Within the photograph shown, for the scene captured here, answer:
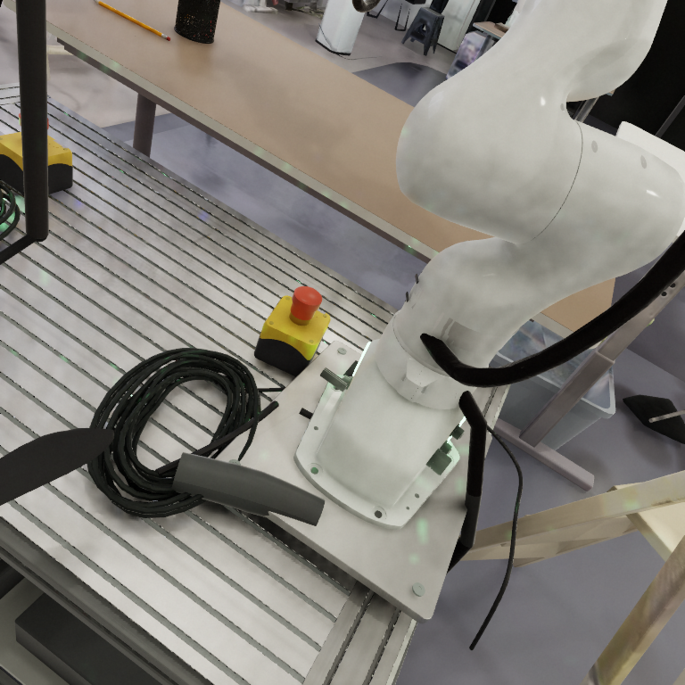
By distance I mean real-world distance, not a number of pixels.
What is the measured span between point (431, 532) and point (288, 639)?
180 millimetres

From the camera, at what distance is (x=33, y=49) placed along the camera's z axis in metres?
0.445

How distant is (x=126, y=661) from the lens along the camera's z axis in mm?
881

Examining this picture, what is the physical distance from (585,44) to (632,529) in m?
1.127

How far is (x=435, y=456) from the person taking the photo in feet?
1.918

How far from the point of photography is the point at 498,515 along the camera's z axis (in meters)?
1.676

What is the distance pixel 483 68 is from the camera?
0.423 meters

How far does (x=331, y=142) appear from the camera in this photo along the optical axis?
999 mm

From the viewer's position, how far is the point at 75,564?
473mm

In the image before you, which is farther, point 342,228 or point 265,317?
point 342,228

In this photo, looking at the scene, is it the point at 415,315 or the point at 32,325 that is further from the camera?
the point at 32,325

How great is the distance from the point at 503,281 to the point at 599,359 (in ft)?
4.303

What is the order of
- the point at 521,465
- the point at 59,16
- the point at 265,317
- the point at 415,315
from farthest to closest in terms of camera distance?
the point at 521,465 > the point at 59,16 > the point at 265,317 > the point at 415,315

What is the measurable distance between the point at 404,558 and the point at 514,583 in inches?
45.46

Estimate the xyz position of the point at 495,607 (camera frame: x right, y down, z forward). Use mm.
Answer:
(169, 292, 604)

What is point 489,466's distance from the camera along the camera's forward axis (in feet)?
5.952

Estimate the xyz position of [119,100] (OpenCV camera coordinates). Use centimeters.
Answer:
(-113.7, -123.7, 280.1)
